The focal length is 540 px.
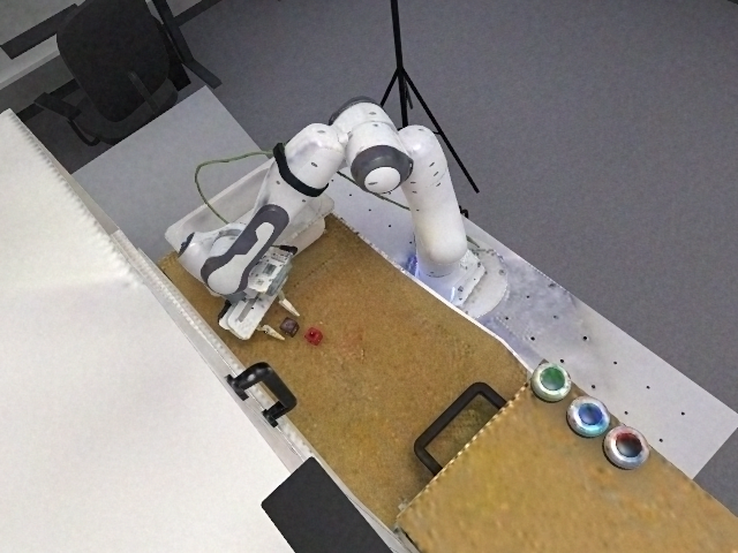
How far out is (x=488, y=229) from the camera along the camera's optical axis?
2.685 metres

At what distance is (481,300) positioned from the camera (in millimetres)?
1578

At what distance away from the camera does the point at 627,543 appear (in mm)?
891

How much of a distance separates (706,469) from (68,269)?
224.5 centimetres

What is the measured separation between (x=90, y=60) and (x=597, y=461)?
241.0cm

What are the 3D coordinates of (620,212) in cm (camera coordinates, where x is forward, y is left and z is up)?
(263.7, -124.1, 31.5)

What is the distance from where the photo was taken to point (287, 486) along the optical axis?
0.327m

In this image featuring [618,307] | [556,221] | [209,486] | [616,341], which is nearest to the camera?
[209,486]

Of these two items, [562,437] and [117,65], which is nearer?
[562,437]

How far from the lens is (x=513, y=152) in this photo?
291.1cm

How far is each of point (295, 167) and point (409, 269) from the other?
726mm

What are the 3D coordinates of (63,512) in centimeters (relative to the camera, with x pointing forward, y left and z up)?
(62.0, 35.3, -27.3)

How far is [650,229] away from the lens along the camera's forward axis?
8.427 feet

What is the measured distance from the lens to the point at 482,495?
955 millimetres

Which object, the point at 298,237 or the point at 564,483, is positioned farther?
the point at 298,237

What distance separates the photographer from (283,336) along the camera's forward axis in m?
1.364

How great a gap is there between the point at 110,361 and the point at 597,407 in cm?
81.1
